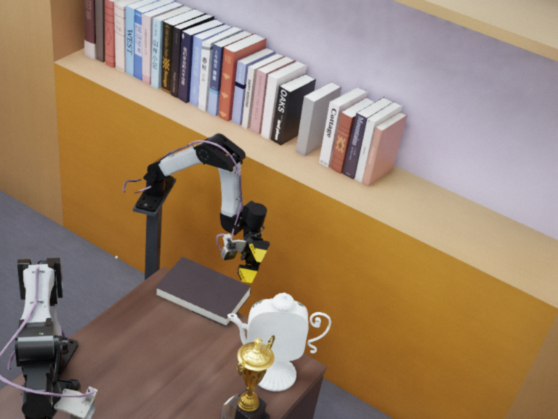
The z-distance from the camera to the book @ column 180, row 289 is 232 cm.
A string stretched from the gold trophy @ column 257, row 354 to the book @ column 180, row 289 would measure 52 cm.
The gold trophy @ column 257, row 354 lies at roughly 187 cm from the camera.
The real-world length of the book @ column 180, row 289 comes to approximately 24 cm.
